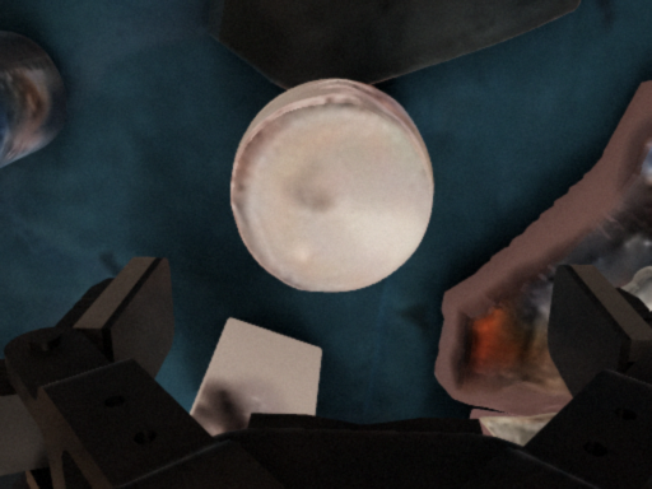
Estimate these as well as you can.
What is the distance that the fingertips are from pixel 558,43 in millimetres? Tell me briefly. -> Close to 176 mm.
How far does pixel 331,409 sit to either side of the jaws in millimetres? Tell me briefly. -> From here, 11 mm left.
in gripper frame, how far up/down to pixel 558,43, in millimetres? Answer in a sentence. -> Move the gripper 47 mm up.
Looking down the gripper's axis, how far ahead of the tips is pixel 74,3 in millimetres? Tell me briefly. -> 148 mm in the pointing direction.
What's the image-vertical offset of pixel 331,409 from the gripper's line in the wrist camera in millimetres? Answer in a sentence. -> You need 133 mm down.
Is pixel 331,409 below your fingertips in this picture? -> Yes.
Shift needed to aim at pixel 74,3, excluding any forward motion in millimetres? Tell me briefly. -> 118 mm left and 63 mm up.
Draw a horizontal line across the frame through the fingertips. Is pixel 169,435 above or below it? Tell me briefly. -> Pixel 169,435 appears below the fingertips in the frame.
